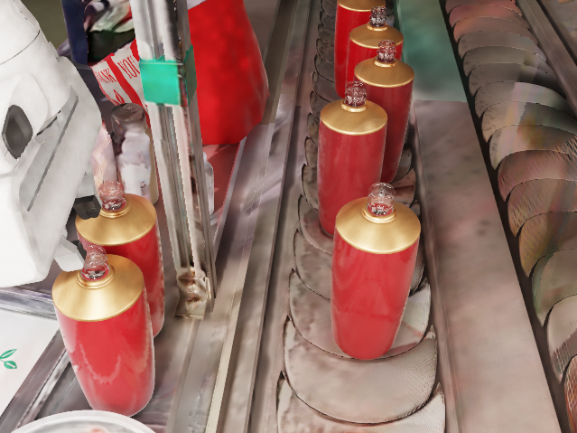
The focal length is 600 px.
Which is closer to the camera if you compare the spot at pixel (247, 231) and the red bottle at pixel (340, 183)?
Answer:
Depth-wise, of the spot at pixel (247, 231) and the red bottle at pixel (340, 183), the nearer is the red bottle at pixel (340, 183).
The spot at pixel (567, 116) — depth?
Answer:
The spot at pixel (567, 116) sits 103.3 centimeters from the camera.
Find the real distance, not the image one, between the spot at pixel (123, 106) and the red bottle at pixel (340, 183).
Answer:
A straight line from the spot at pixel (123, 106) to the red bottle at pixel (340, 183) would be 31.1 centimeters long.
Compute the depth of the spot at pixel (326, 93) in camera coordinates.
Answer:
In camera coordinates, the spot at pixel (326, 93) has a depth of 108.9 centimeters.
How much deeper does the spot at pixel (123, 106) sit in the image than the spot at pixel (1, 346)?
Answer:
Relative to the camera, the spot at pixel (123, 106) is deeper than the spot at pixel (1, 346) by 12.2 centimeters.
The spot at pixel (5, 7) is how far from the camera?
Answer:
From the viewpoint of this photo, the spot at pixel (5, 7) is 35.8 centimeters away.
